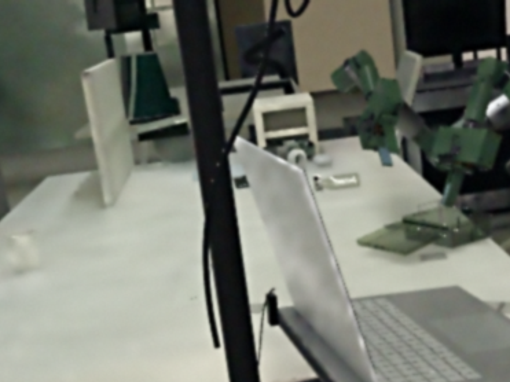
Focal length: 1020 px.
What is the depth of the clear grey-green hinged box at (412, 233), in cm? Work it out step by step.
True size ≈ 27.6 cm
Edges: (357, 242), (492, 221)
Apparent size = sqrt((492 - 357)^2 + (242 - 221)^2) = 137 px
Depth = focal length * true size / apparent size = 1020 * 27.6 / 137 = 205.5 cm
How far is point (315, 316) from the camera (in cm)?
123.0
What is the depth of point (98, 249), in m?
2.424
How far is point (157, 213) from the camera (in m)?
2.772
